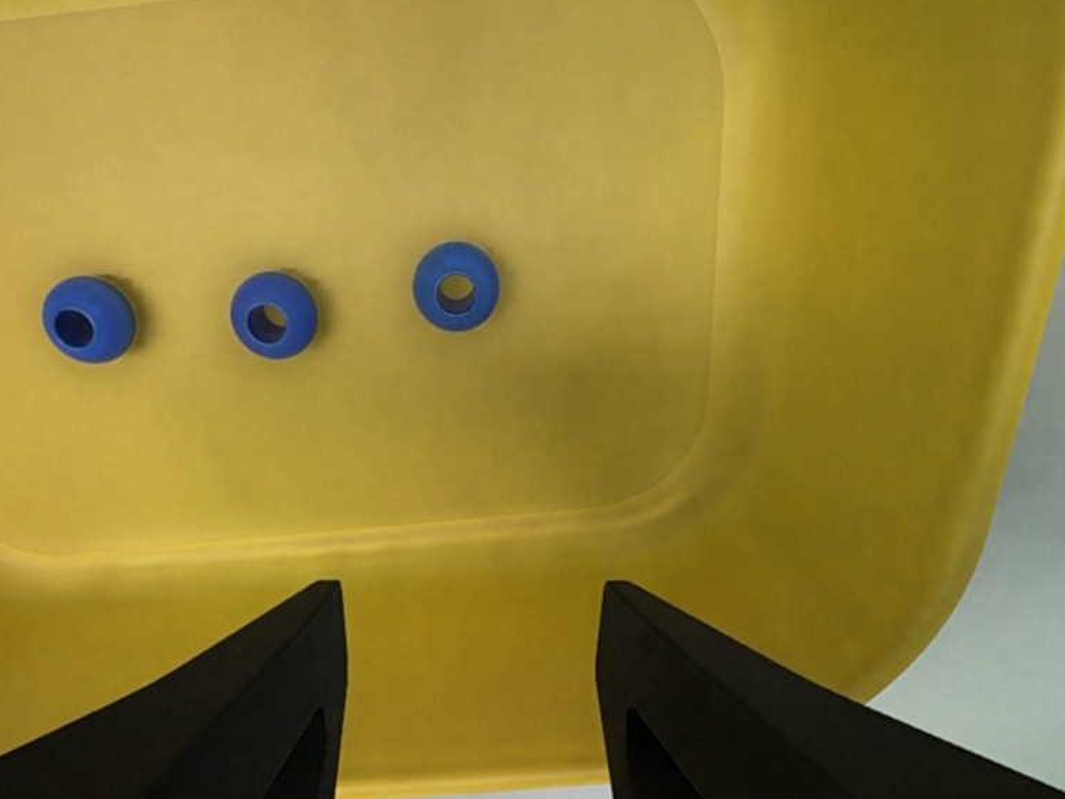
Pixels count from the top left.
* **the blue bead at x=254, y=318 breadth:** 0.018 m.
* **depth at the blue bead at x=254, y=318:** 0.151 m.
